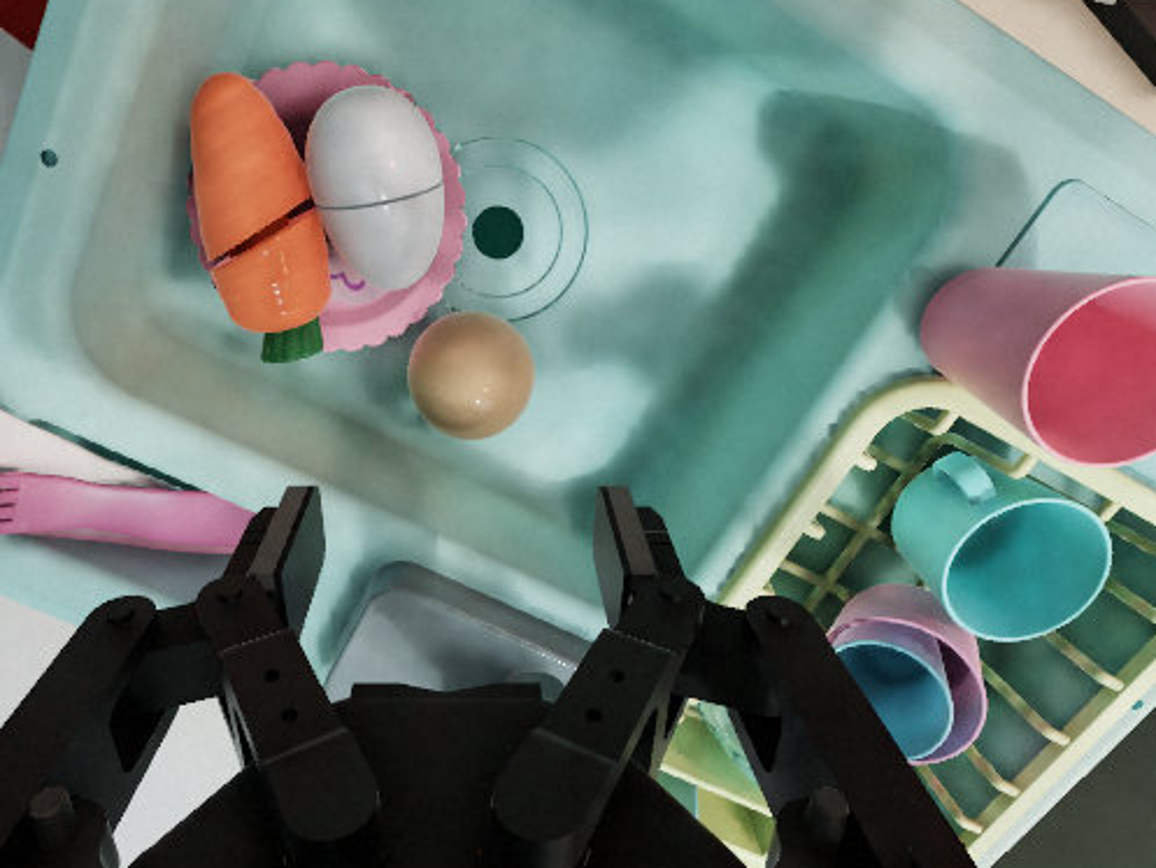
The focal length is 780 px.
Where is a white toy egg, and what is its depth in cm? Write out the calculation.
Position in the image: (366, 168)
Opposite edges: (353, 86), (404, 288)
Apparent size = √((404 - 353)² + (288 - 86)²) = 208 px
Actual size ≈ 5.9 cm
Distance from the camera = focal length · actual size / apparent size = 780 · 5.9 / 208 = 22.1 cm
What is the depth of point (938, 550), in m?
0.235
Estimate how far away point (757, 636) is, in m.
0.135
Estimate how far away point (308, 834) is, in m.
0.094
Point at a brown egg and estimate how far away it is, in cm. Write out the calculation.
Position in the image: (482, 373)
Opposite edges: (471, 310), (471, 439)
Apparent size = 439 - 310 = 129 px
Actual size ≈ 4.3 cm
Distance from the camera = focal length · actual size / apparent size = 780 · 4.3 / 129 = 26.0 cm
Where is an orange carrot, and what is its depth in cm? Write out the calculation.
Position in the image: (226, 122)
Opposite edges: (219, 72), (296, 360)
Apparent size = √((296 - 219)² + (360 - 72)²) = 298 px
Actual size ≈ 8.5 cm
Distance from the camera = focal length · actual size / apparent size = 780 · 8.5 / 298 = 22.2 cm
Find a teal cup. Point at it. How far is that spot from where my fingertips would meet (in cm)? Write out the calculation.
Where the fingertips would meet: pixel (458, 517), depth ≈ 19.1 cm
Teal cup: pixel (1001, 587), depth ≈ 25.8 cm
Forward = object depth - fingertip depth = 25.8 - 19.1 = 6.7 cm
Right of the fingertips ≈ 17.8 cm
Down from the fingertips ≈ 3.0 cm
Straight-line distance = √(forward² + right² + down²) = √(6.7² + 17.8² + 3.0²) = 19.3 cm
